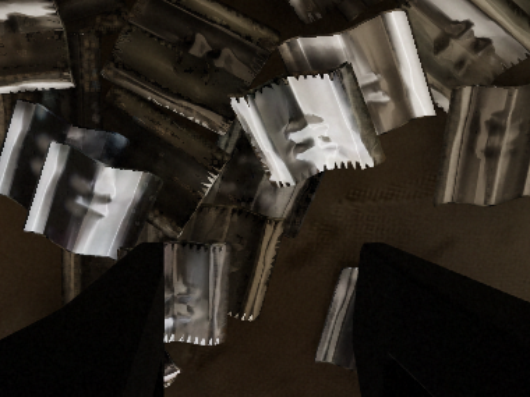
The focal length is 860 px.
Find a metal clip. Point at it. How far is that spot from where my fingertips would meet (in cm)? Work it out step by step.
Where the fingertips would meet: at (259, 287), depth: about 10.6 cm
Metal clip: at (191, 82), depth: about 10.8 cm
Forward = object depth - fingertip depth = 10.8 - 10.6 = 0.2 cm
Right of the fingertips: about -0.8 cm
Down from the fingertips: about -2.5 cm
Distance = sqrt(forward^2 + right^2 + down^2) = sqrt(0.2^2 + (-0.8)^2 + (-2.5)^2) = 2.6 cm
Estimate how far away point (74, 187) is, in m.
0.112
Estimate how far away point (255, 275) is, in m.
0.120
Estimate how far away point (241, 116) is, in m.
0.104
